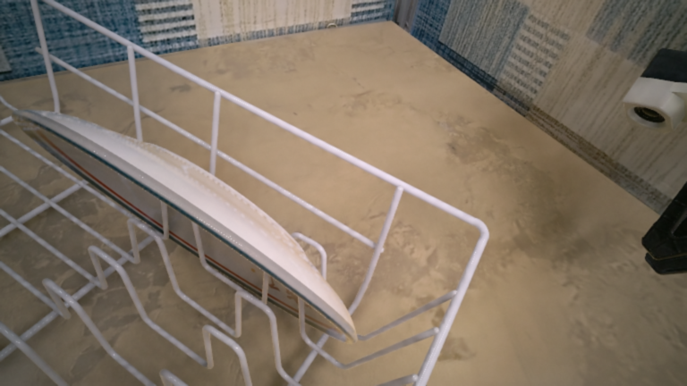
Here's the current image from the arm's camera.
1. Tell me how far into the scene the spot at pixel (x=261, y=320) sits, measured from the camera. Measure in centimetres.
About 30.4 centimetres from the camera.
2. Tell me how far into the scene the white dish rack near (x=442, y=334) sits, measured from the camera. Measure in centimetres.
About 19.1 centimetres from the camera.
3. Tell me how far into the scene the spot at pixel (x=626, y=377) sits, measured from the camera. Measure in centimetres.
About 31.8 centimetres from the camera.
4. Tell me how far into the scene the spot at pixel (x=231, y=55) sits, measured from the camera. Measure in centimetres.
About 53.8 centimetres from the camera.
5. Tell me how far into the scene the spot at pixel (x=245, y=42) sits, measured from the camera. Measure in centimetres.
About 56.6 centimetres from the camera.
6. Tell me how far into the scene the spot at pixel (x=318, y=245) sits, measured from the camera. Measure in centimetres.
About 24.9 centimetres from the camera.
7. I'd like the distance from the camera to the spot at pixel (x=108, y=151). Measure in centimetres.
Roughly 14.1 centimetres.
8. What depth does the camera see the spot at pixel (x=419, y=69) at? Measure in centimetres.
59.2 centimetres from the camera.
